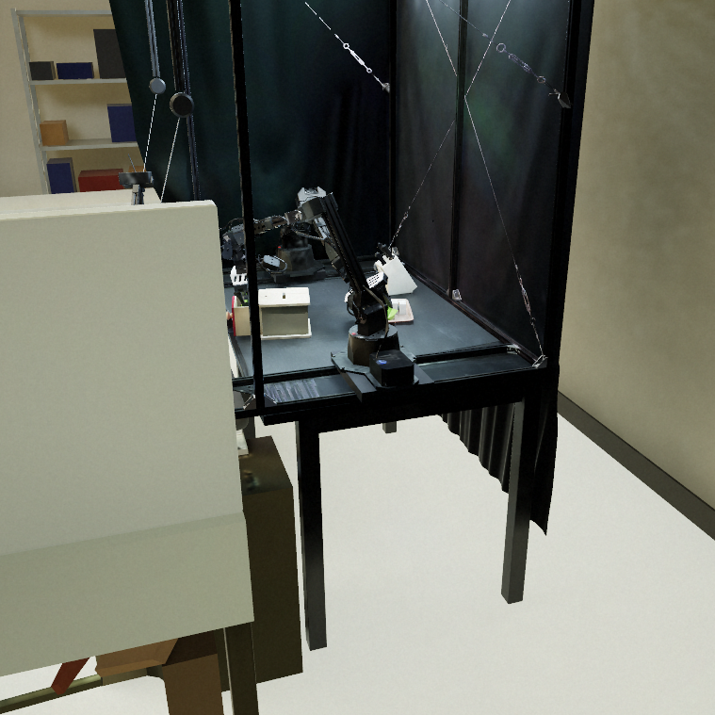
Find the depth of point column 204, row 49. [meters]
2.53 m
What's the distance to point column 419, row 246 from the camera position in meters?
2.73 m
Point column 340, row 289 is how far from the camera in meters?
2.62 m
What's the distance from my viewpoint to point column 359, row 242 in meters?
2.94 m
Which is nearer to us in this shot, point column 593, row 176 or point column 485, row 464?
point column 485, row 464
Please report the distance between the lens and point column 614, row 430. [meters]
2.99 m
